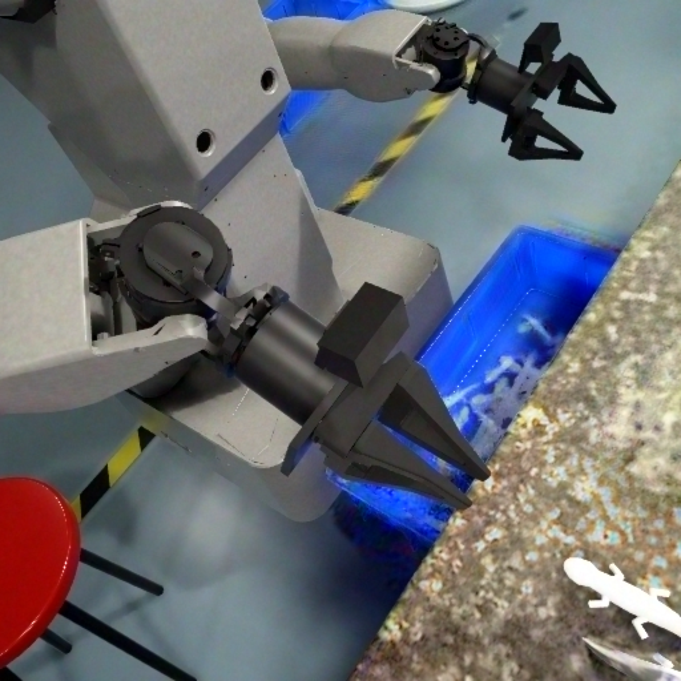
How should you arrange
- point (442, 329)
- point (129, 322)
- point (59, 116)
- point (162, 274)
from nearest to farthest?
1. point (162, 274)
2. point (129, 322)
3. point (59, 116)
4. point (442, 329)

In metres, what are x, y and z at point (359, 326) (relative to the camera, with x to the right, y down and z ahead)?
(0.009, -0.007, 0.366)

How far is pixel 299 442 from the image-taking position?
1.348 feet

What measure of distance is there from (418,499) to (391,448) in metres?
0.932

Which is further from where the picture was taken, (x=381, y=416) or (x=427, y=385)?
(x=381, y=416)

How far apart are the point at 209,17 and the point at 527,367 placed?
2.763 feet

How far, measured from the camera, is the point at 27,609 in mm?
930

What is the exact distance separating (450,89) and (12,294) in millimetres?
713

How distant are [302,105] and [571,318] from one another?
1.048 meters

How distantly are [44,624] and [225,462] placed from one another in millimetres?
405

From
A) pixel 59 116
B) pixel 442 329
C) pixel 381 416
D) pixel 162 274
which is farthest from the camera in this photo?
pixel 442 329

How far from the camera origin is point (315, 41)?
1.088 meters

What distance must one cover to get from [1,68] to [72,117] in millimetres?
122

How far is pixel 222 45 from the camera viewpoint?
873mm

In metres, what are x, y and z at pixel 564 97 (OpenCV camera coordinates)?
(0.289, -0.313, 0.998)

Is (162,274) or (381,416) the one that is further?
(381,416)

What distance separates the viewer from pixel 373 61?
1018 millimetres

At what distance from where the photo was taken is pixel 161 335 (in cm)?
44.5

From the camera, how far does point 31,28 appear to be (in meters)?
0.875

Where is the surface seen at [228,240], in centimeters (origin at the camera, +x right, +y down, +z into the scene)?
(-15.4, -13.8, 106.3)

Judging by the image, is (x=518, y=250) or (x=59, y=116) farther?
(x=518, y=250)

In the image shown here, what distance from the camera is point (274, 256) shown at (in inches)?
45.19

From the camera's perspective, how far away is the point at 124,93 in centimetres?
85.7
